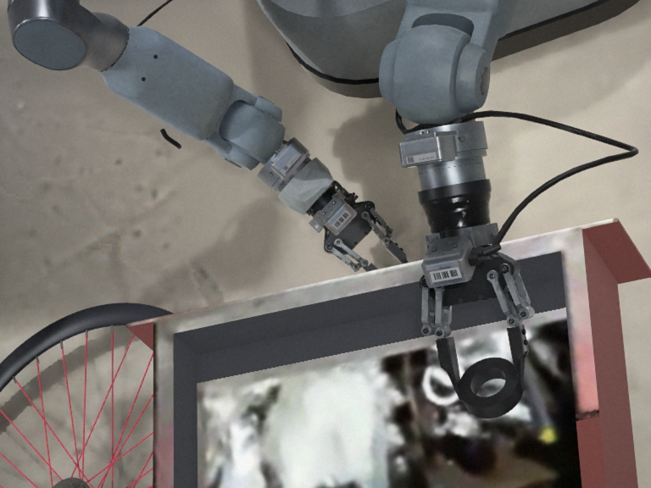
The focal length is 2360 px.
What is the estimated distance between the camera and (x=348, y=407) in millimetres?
2290

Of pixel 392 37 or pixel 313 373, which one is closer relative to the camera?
pixel 313 373

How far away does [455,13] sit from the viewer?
2.224 m

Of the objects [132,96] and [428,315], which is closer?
[428,315]

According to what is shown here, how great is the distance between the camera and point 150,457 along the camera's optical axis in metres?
3.156

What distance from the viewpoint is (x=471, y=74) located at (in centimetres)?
216.9

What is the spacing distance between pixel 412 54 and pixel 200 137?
1020 millimetres

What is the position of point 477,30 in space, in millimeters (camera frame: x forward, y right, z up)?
(2206, 142, 199)

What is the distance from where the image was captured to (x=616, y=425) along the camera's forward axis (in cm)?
217.8

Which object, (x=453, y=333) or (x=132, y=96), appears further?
(x=132, y=96)

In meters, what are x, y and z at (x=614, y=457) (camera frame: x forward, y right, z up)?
(2.144, 0.263, -0.194)

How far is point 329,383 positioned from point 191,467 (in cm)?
15.8

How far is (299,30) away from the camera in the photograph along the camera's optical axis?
10.546ft

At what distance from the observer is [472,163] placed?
2184mm

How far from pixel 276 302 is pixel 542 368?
272 mm

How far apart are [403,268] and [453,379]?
0.421 ft

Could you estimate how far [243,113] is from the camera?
10.464 feet
